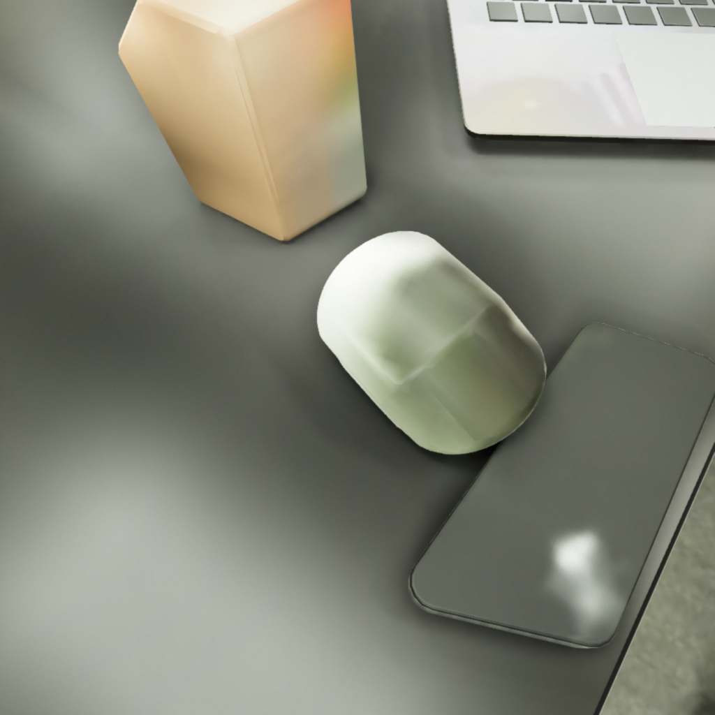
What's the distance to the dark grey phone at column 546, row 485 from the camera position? approximately 19.5cm
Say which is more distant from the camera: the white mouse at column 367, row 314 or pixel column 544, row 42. pixel column 544, row 42
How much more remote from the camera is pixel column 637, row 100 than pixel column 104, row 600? approximately 9.7cm
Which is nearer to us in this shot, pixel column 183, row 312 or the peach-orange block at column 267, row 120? the peach-orange block at column 267, row 120
